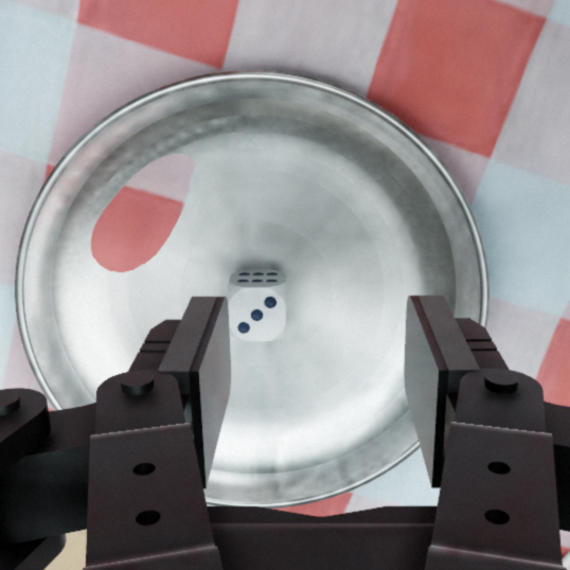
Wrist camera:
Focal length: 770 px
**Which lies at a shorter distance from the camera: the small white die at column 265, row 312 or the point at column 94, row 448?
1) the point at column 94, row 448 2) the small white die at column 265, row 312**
1

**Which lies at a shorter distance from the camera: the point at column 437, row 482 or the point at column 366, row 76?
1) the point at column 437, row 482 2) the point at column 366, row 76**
1

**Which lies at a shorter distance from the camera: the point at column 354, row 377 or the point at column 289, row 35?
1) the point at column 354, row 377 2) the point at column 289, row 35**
2

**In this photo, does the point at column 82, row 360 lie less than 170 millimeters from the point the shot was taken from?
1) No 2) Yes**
1

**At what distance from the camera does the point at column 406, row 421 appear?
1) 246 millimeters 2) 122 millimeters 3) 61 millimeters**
1

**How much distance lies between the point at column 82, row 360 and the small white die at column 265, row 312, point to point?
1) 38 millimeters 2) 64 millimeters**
2

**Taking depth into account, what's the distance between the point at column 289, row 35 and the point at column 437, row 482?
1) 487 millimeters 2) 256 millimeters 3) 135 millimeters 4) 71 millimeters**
3

